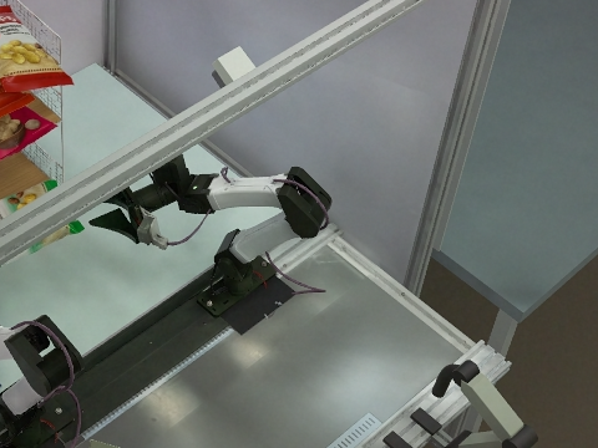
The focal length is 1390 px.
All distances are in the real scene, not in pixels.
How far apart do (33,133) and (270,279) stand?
63.5 cm

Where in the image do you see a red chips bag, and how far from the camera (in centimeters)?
(19, 62), 287.6 centimeters

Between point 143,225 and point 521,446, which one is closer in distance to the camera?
point 521,446

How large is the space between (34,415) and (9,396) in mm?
89

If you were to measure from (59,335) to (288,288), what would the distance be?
763 mm

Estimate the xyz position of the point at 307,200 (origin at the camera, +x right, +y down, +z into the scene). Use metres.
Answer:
(0.017, -0.048, 2.913)

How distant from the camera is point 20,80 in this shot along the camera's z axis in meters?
2.863

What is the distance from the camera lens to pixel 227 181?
2959 millimetres

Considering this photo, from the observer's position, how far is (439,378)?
2.773 m

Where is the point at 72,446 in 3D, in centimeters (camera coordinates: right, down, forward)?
(-46.0, 45.2, 283.8)

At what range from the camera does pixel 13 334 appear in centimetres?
257.8

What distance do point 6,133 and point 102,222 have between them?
27.9 cm

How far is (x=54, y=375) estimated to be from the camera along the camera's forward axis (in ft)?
8.299

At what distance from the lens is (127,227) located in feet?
9.930

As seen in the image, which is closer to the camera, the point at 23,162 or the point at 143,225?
the point at 143,225

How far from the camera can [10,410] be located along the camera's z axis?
2.738 meters

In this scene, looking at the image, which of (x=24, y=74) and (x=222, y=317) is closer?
(x=24, y=74)

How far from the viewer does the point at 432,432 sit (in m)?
2.970
